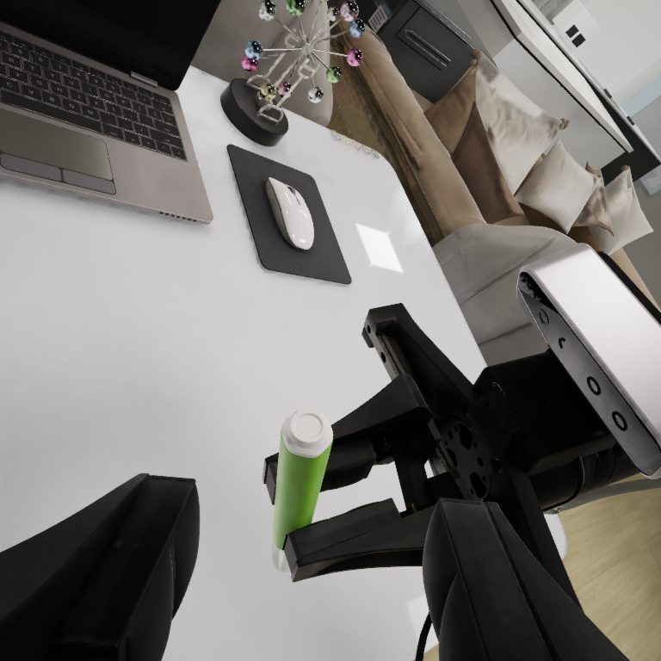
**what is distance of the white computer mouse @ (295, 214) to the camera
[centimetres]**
approx. 68.4cm

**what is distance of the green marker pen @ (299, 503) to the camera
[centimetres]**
approx. 17.3cm

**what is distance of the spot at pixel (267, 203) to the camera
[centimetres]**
approx. 70.0cm

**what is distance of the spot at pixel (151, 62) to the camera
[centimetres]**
approx. 62.8cm

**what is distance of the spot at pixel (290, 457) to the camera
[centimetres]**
approx. 14.9cm

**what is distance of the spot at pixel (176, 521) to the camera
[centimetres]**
approx. 9.9cm

